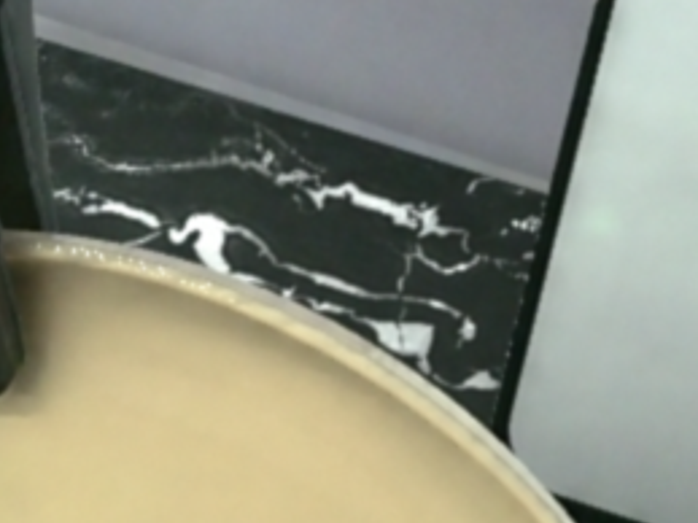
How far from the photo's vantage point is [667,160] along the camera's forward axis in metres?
0.71

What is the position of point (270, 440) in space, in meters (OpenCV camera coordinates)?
(-0.012, 0.028, 0.395)

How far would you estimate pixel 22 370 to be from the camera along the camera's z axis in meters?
0.40

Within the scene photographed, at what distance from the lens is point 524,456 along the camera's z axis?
75.4cm

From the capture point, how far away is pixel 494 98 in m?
0.90

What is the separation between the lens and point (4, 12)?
1.204 feet

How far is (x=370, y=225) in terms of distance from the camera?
84.3 cm

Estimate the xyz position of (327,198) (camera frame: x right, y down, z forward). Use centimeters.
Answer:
(-0.7, -2.1, 85.0)

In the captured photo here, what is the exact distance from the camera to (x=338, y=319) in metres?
0.82

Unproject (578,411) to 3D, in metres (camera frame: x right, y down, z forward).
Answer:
(0.067, 0.044, 0.744)

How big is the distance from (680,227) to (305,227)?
0.546 feet

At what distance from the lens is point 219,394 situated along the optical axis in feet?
1.29

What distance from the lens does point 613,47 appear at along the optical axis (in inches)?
27.76
